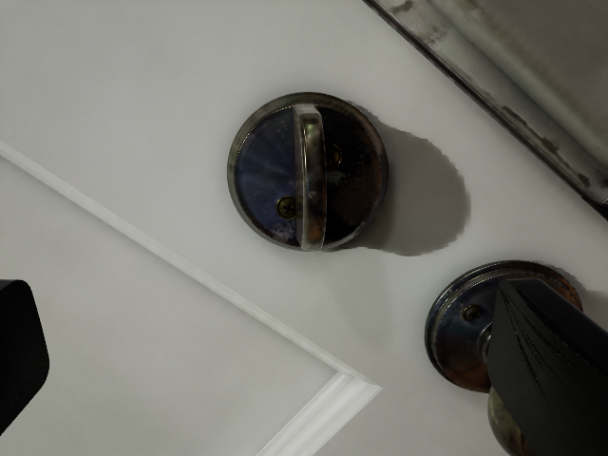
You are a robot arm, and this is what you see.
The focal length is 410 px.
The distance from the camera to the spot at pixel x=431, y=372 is 0.196 meters.
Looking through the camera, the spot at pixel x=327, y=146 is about 0.147 meters away.
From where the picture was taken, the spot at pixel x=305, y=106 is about 0.136 meters away.
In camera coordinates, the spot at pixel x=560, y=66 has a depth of 0.127 meters.
